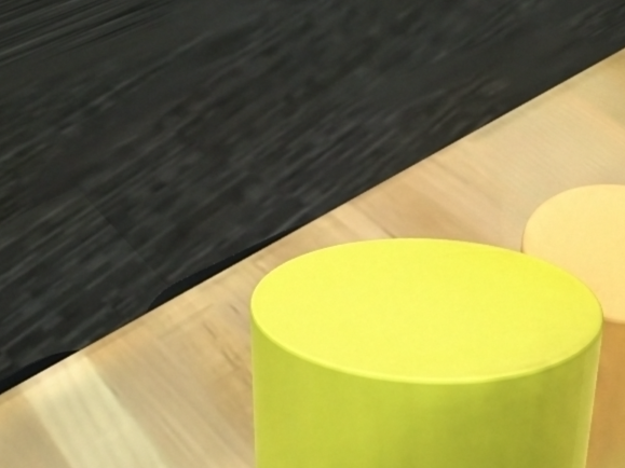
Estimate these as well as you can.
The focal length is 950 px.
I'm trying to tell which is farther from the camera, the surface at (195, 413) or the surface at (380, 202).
The surface at (380, 202)
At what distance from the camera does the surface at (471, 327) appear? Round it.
10 cm
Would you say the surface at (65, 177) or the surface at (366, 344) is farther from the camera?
The surface at (65, 177)
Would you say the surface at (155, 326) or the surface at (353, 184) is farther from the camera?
The surface at (353, 184)
